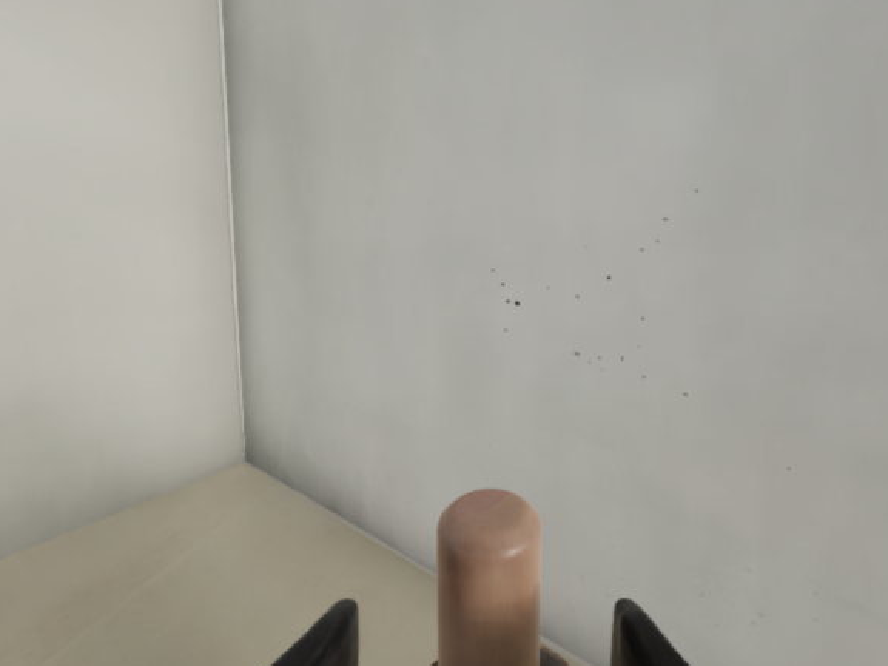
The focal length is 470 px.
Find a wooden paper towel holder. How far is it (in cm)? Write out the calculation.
Location: (475, 608)
Edges: (438, 599), (540, 599)
Apparent span = 540 − 438 = 102 px
Physical span ≈ 2.4 cm
Distance from the camera = focal length × physical span / apparent span = 470 × 2.4 / 102 = 11.1 cm
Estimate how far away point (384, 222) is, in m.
0.53
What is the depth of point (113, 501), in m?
0.64
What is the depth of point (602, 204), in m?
0.38
